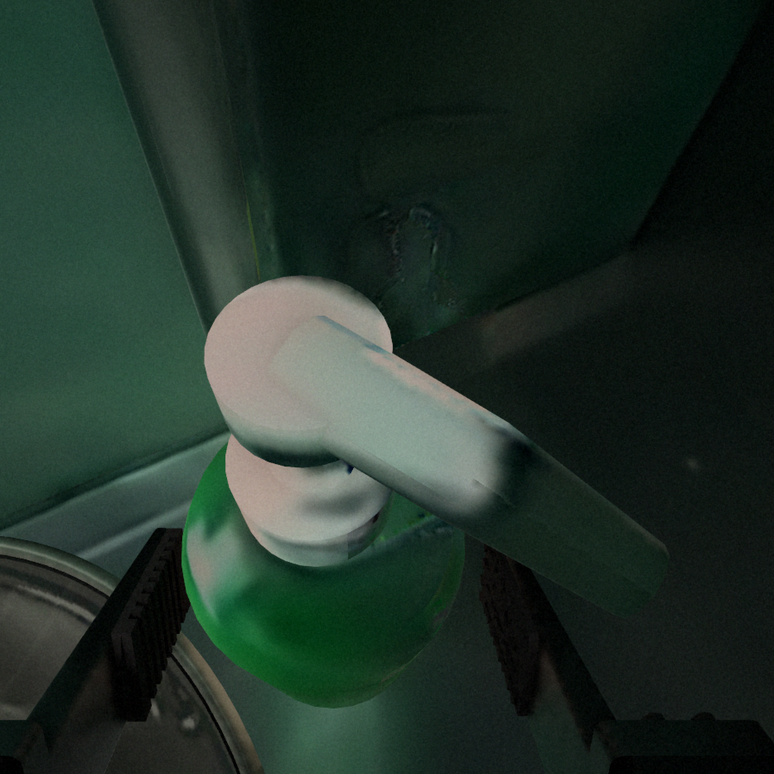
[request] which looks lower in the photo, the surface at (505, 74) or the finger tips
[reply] The finger tips
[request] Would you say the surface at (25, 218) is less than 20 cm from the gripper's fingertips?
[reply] Yes
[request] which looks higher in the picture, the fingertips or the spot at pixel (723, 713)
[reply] The fingertips
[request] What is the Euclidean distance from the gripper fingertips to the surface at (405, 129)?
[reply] Roughly 12.8 cm
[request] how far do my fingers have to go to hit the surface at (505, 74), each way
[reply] Right 5.1 cm, then up 12.7 cm, then forward 6.6 cm
